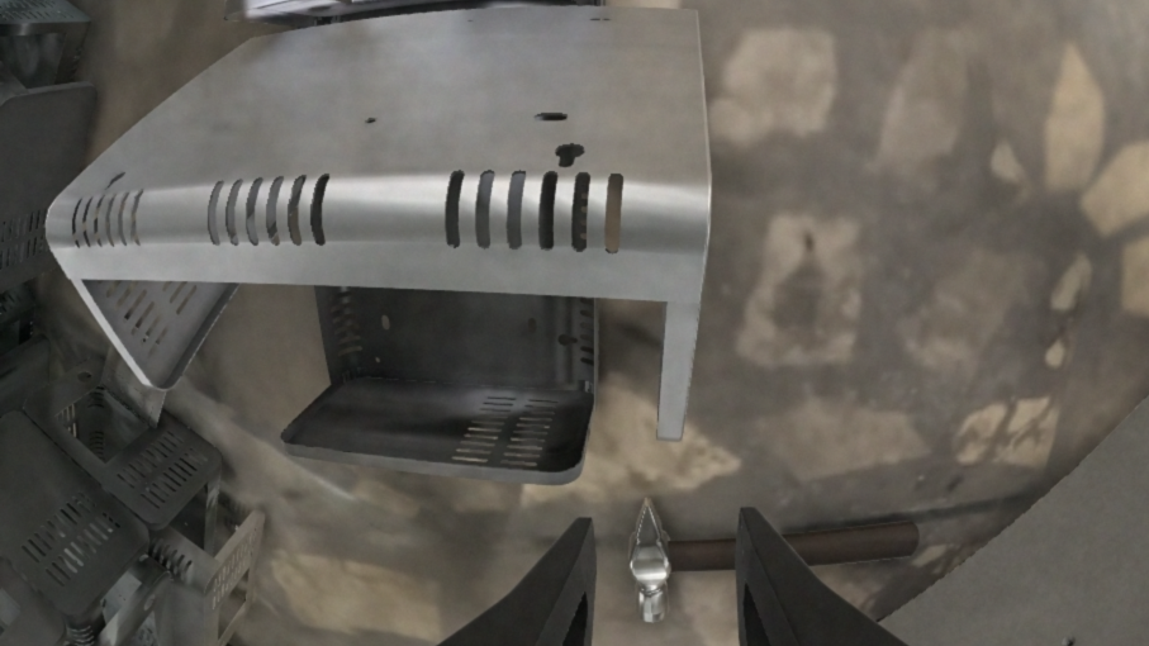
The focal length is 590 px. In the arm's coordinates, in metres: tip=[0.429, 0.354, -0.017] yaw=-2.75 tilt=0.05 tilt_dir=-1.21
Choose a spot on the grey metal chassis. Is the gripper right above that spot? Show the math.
Grey metal chassis: at (199, 189)
Going straight down, the gripper lands at: (666, 374)
Error right in the image ≈ -0.145 m
Error up in the image ≈ 0.068 m
Image right, in the arm's axes = (cos(yaw), sin(yaw)) = (cos(-2.75), sin(-2.75)) = (-0.924, -0.382)
Image up, in the arm's axes = (-sin(yaw), cos(yaw)) = (0.382, -0.924)
Move = error right * image right + error up * image up = -0.145 * (-0.924, -0.382) + 0.068 * (0.382, -0.924) = (0.160, -0.007) m
Goal = tip + move = (0.429, 0.354) + (0.160, -0.007) = (0.589, 0.347) m
Distance to move = sqrt(0.160^2 + (-0.007)^2) = 0.160 m
Lined up (within 0.02 m)? 0.160 >= 0.02, so no
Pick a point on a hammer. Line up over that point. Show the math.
Hammer: at (646, 546)
Going straight down, the gripper lands at: (666, 374)
Error right in the image ≈ -0.015 m
Error up in the image ≈ -0.218 m
Image right, in the arm's axes = (cos(yaw), sin(yaw)) = (cos(-2.75), sin(-2.75)) = (-0.924, -0.382)
Image up, in the arm's axes = (-sin(yaw), cos(yaw)) = (0.382, -0.924)
Move = error right * image right + error up * image up = -0.015 * (-0.924, -0.382) + (-0.218) * (0.382, -0.924) = (-0.069, 0.207) m
Goal = tip + move = (0.429, 0.354) + (-0.069, 0.207) = (0.360, 0.561) m
Distance to move = sqrt((-0.069)^2 + 0.207^2) = 0.218 m
Lined up already (within 0.02 m)? 0.218 >= 0.02, so no
